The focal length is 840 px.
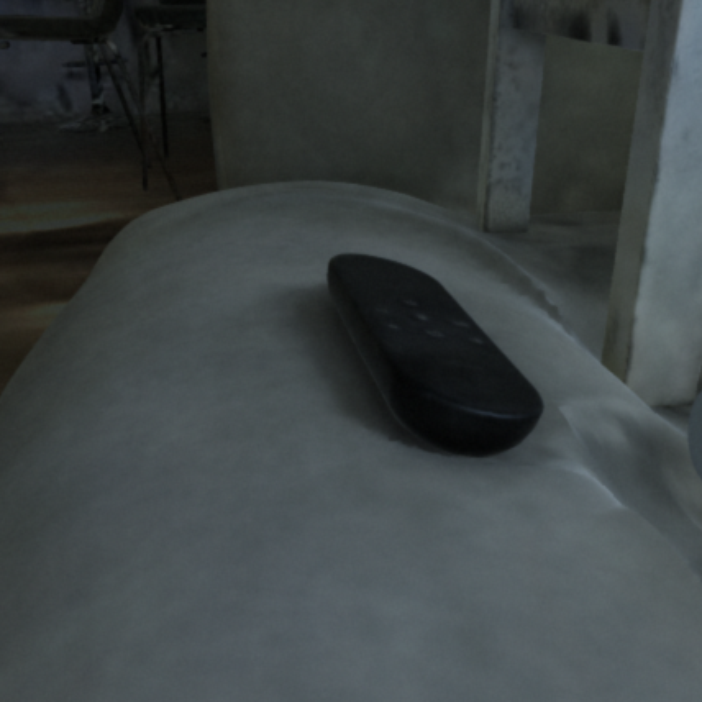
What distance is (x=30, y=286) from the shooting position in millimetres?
1682

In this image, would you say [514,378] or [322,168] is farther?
[322,168]

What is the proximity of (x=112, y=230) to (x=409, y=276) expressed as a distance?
1.909 meters

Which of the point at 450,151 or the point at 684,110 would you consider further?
the point at 450,151

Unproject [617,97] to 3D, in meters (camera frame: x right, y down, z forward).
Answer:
(0.209, -0.199, 0.665)

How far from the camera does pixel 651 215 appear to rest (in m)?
0.299

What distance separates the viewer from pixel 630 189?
1.034 feet

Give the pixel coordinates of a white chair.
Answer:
(673,146)

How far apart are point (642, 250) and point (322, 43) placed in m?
0.409

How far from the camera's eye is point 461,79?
0.653m

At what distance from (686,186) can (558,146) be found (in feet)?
1.306

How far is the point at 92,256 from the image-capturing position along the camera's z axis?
1.856 m

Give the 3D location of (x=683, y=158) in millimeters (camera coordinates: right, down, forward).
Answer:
(114, -66, 292)

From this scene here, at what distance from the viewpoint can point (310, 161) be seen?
66.1cm

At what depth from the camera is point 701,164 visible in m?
0.293

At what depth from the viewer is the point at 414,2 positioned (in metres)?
0.637

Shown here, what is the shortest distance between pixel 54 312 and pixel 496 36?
1195mm

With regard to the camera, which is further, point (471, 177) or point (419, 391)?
point (471, 177)
